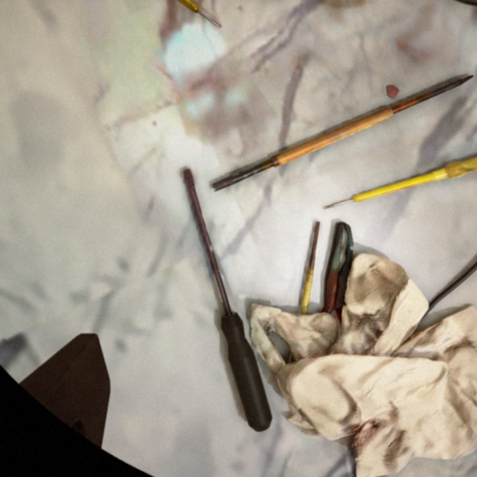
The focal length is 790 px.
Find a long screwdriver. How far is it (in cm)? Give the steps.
Pixel: (257, 395)
Edges: (187, 169), (262, 431)
Size in pixels = sqrt((262 - 187)**2 + (431 - 169)**2) = 273 px
Physical size ~ 26.1 cm
Distance from the camera = focal length * physical size / size in pixels = 790 * 26.1 / 273 = 75.5 cm
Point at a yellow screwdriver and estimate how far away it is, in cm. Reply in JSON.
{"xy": [460, 170], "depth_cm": 79.5}
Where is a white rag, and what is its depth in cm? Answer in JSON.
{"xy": [461, 387], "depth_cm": 84.3}
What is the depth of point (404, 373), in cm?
77.0
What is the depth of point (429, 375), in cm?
79.0
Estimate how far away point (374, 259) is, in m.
0.774
